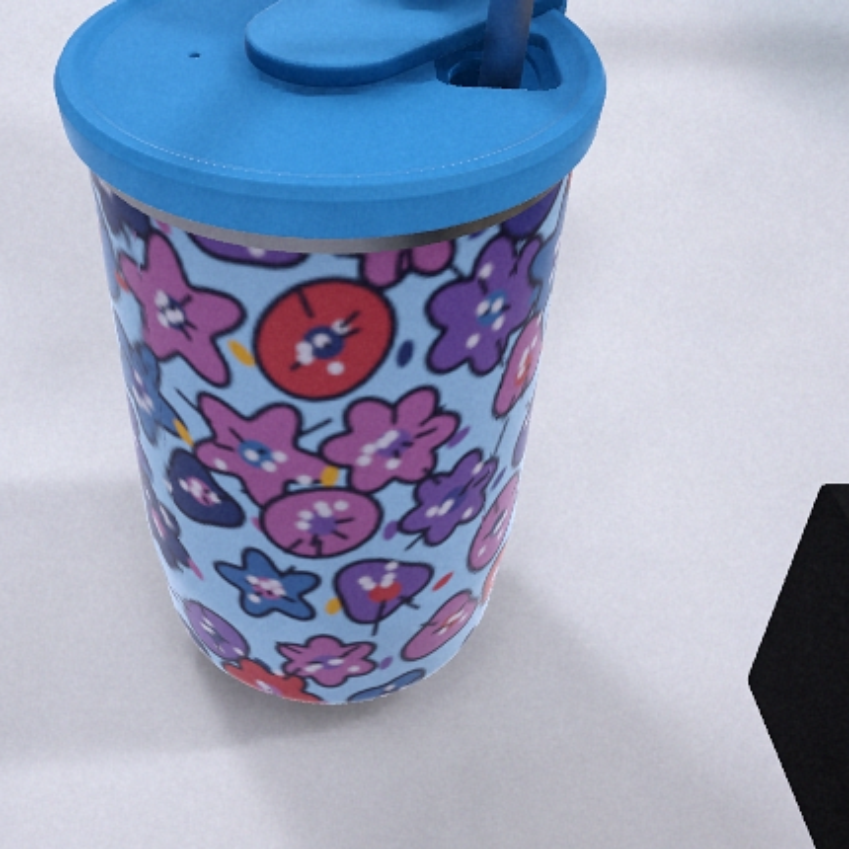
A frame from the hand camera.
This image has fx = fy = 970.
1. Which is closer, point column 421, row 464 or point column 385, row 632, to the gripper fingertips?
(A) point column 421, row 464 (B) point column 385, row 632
(A) point column 421, row 464
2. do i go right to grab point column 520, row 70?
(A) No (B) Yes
(B) Yes
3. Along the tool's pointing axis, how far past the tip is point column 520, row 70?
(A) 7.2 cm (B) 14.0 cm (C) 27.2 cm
(A) 7.2 cm
